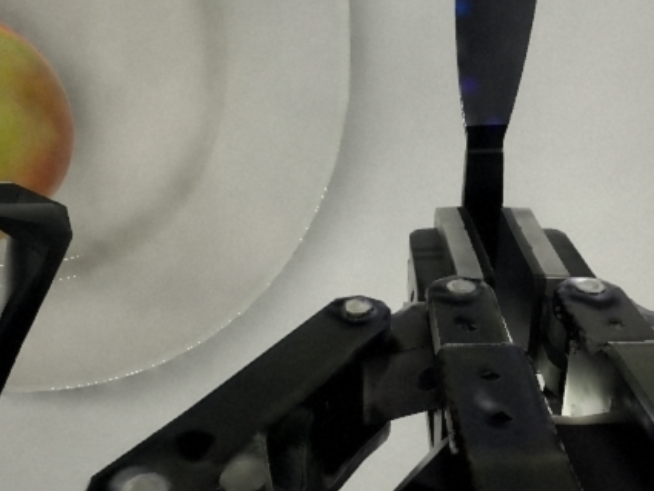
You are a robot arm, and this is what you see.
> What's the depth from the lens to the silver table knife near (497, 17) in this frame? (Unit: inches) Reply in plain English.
The depth is 5.6 inches.
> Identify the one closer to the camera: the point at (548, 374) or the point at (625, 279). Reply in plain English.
It looks like the point at (548, 374) is nearer.
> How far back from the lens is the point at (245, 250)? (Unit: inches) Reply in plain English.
Roughly 9.4 inches.
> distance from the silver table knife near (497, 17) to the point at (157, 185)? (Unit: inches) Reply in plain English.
Looks like 5.7 inches.
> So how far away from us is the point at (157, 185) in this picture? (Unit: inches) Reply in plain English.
9.8 inches from the camera.
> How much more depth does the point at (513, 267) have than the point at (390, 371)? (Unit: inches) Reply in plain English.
1.2 inches.
